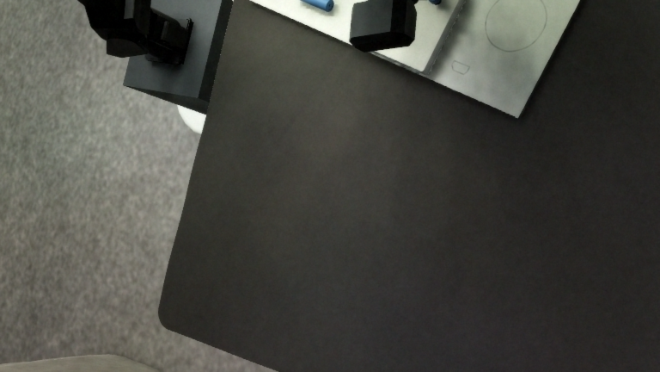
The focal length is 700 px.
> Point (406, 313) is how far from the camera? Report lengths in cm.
73.5 centimeters
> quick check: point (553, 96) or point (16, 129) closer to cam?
point (553, 96)
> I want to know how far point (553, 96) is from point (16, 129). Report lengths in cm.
199.8 centimeters
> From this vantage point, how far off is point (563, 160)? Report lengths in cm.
68.0 centimeters
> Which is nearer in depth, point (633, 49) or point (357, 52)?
point (633, 49)
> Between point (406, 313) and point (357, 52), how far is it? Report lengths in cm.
30.0 centimeters
